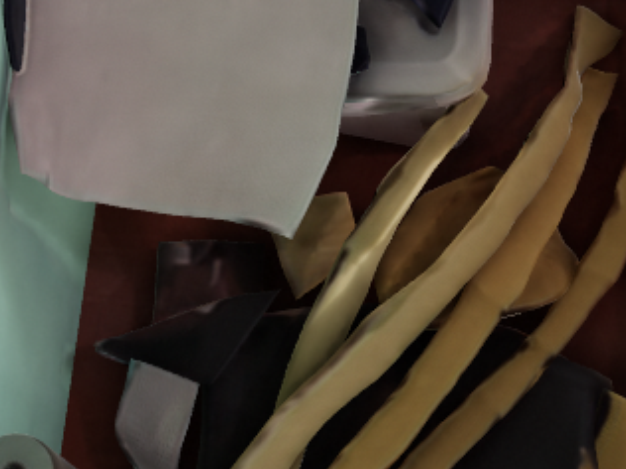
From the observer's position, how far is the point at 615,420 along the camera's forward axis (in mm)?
886

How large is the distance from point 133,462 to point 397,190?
0.192 metres

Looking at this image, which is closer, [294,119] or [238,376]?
[294,119]

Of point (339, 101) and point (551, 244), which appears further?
point (551, 244)

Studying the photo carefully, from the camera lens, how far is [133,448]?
93.5 cm

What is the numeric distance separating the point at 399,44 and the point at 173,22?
0.339 ft

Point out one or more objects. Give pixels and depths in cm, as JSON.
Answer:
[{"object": "thin tan strips", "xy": [518, 262], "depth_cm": 88.1}]

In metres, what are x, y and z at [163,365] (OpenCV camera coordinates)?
(-0.074, 0.065, 0.934)

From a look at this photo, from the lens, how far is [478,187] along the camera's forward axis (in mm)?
909

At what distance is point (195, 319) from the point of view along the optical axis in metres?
0.930

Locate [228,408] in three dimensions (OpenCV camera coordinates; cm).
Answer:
(-4.1, 8.5, 92.0)

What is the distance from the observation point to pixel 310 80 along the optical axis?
0.848 meters

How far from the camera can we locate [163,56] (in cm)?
85.3

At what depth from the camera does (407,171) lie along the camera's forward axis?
0.876 meters

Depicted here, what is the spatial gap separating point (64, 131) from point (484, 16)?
0.198 meters

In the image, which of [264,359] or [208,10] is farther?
[264,359]

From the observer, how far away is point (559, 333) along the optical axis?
899 millimetres

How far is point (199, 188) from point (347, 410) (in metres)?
0.134
